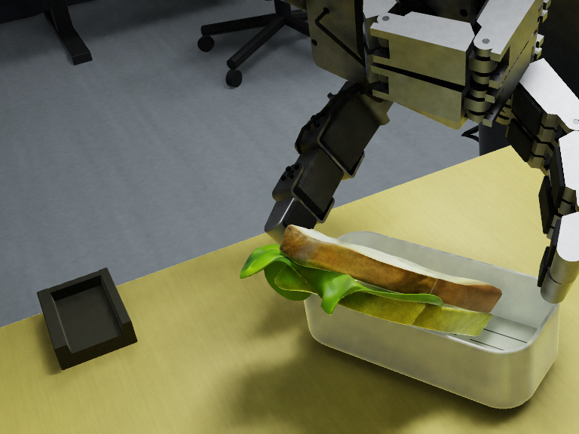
Measured from the camera, the spot at (511,104) is 52 cm away.
The range from the camera to the spot at (344,63) is 59 cm.
The spot at (332,205) appears at a camera distance of 58 cm.
